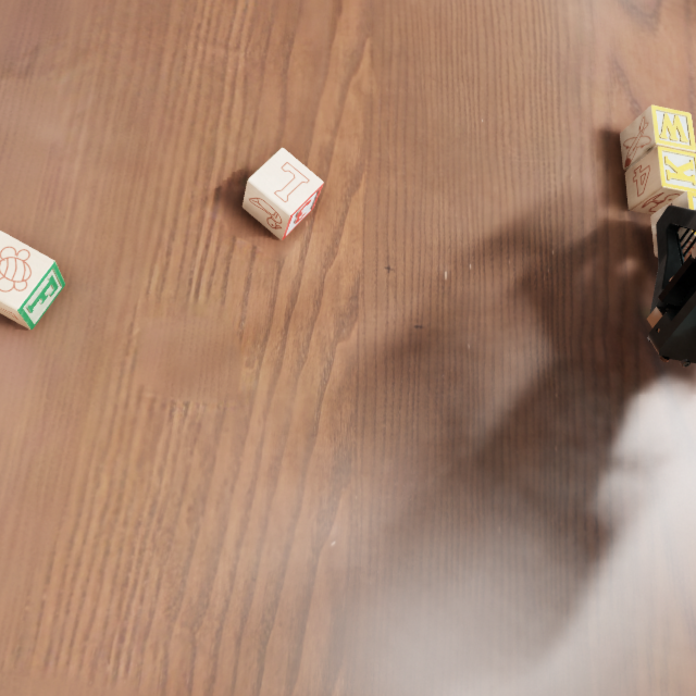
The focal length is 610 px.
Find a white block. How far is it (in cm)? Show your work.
Position in the image: (283, 191)
Edges: (257, 220), (304, 166)
Size in pixels = √((304 - 257)² + (220 - 166)²) = 72 px
True size ≈ 4.0 cm
Depth = focal length · true size / size in pixels = 610 · 4.0 / 72 = 33.9 cm
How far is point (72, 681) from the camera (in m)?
0.266
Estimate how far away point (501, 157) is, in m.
0.394
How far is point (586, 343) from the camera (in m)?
0.366
